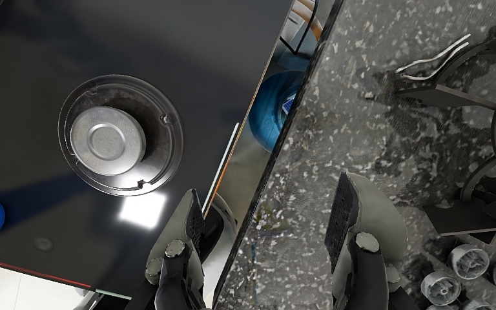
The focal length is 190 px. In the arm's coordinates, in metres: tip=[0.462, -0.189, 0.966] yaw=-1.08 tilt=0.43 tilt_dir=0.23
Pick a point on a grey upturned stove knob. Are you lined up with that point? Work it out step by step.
Grey upturned stove knob: pixel (469, 259)
Going straight down, the gripper lands at: (243, 125)
Gap right in the picture ≈ 0.255 m
Gap up in the picture ≈ -0.141 m
Picture right, in the arm's axes = (cos(yaw), sin(yaw)) = (cos(-1.08), sin(-1.08)) = (0.471, -0.882)
Picture up, in the arm's axes = (-sin(yaw), cos(yaw)) = (0.882, 0.471)
Move = gap right × picture right + gap up × picture up = 0.255 × (0.471, -0.882) + (-0.141) × (0.882, 0.471) = (-0.004, -0.291) m
Target = tip + move = (0.462, -0.189) + (-0.004, -0.291) = (0.458, -0.480) m
Distance to move = √((-0.004)² + (-0.291)²) = 0.291 m
Lined up (within 0.02 m)? 0.291 ≥ 0.02, so no
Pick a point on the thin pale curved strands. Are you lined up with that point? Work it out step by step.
Thin pale curved strands: pixel (452, 45)
Going straight down, the gripper lands at: (243, 125)
Gap right in the picture ≈ 0.215 m
Gap up in the picture ≈ 0.107 m
Picture right, in the arm's axes = (cos(yaw), sin(yaw)) = (cos(-1.08), sin(-1.08)) = (0.471, -0.882)
Picture up, in the arm's axes = (-sin(yaw), cos(yaw)) = (0.882, 0.471)
Move = gap right × picture right + gap up × picture up = 0.215 × (0.471, -0.882) + 0.107 × (0.882, 0.471) = (0.196, -0.139) m
Target = tip + move = (0.462, -0.189) + (0.196, -0.139) = (0.658, -0.328) m
Distance to move = √(0.196² + (-0.139)²) = 0.240 m
Lined up (within 0.02 m)? 0.240 ≥ 0.02, so no
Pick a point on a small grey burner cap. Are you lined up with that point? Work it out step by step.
Small grey burner cap: pixel (109, 145)
Going straight down, the gripper lands at: (243, 125)
Gap right in the picture ≈ -0.156 m
Gap up in the picture ≈ 0.026 m, after correcting for the viewing angle (in raw pixels, the point is below the landing spot)
Picture right, in the arm's axes = (cos(yaw), sin(yaw)) = (cos(-1.08), sin(-1.08)) = (0.471, -0.882)
Picture up, in the arm's axes = (-sin(yaw), cos(yaw)) = (0.882, 0.471)
Move = gap right × picture right + gap up × picture up = -0.156 × (0.471, -0.882) + 0.026 × (0.882, 0.471) = (-0.051, 0.150) m
Target = tip + move = (0.462, -0.189) + (-0.051, 0.150) = (0.411, -0.039) m
Distance to move = √((-0.051)² + 0.150²) = 0.158 m
Lined up (within 0.02 m)? 0.158 ≥ 0.02, so no
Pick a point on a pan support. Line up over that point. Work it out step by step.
Pan support: pixel (462, 212)
Going straight down, the gripper lands at: (243, 125)
Gap right in the picture ≈ 0.223 m
Gap up in the picture ≈ -0.070 m
Picture right, in the arm's axes = (cos(yaw), sin(yaw)) = (cos(-1.08), sin(-1.08)) = (0.471, -0.882)
Picture up, in the arm's axes = (-sin(yaw), cos(yaw)) = (0.882, 0.471)
Move = gap right × picture right + gap up × picture up = 0.223 × (0.471, -0.882) + (-0.070) × (0.882, 0.471) = (0.043, -0.230) m
Target = tip + move = (0.462, -0.189) + (0.043, -0.230) = (0.505, -0.419) m
Distance to move = √(0.043² + (-0.230)²) = 0.234 m
Lined up to begin with (within 0.02 m)? 0.234 ≥ 0.02, so no
